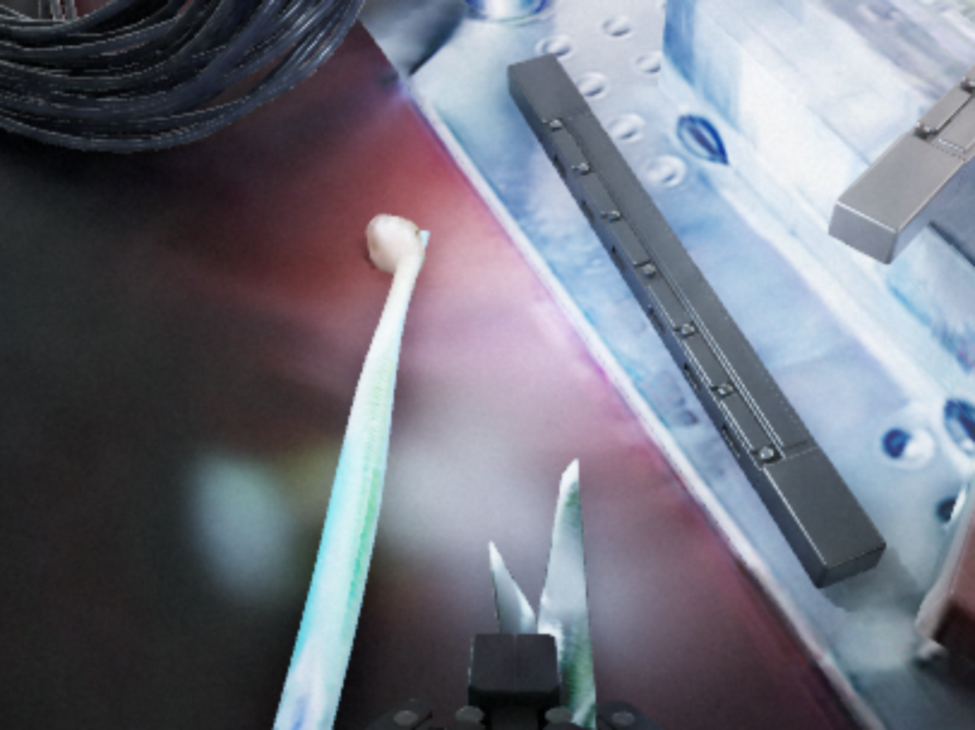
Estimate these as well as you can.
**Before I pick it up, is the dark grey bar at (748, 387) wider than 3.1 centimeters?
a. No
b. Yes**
a

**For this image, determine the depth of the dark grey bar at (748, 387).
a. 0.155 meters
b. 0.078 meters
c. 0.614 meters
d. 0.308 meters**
d

